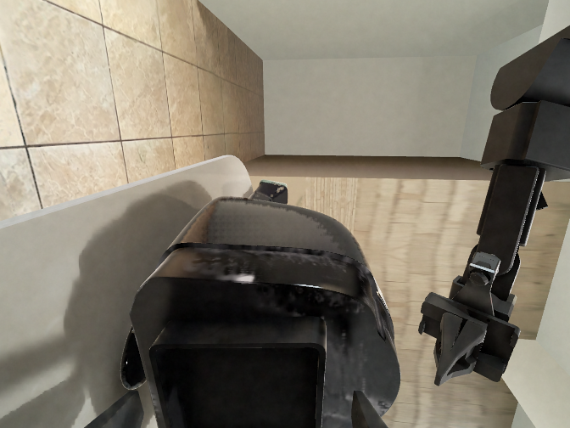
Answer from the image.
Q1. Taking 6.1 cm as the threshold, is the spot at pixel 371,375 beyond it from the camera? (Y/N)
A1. Y

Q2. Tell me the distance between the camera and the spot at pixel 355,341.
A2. Approx. 12 cm

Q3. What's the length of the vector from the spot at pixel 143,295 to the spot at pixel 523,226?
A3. Approx. 46 cm

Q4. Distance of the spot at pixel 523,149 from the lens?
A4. Approx. 39 cm

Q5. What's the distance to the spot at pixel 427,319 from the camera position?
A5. Approx. 40 cm

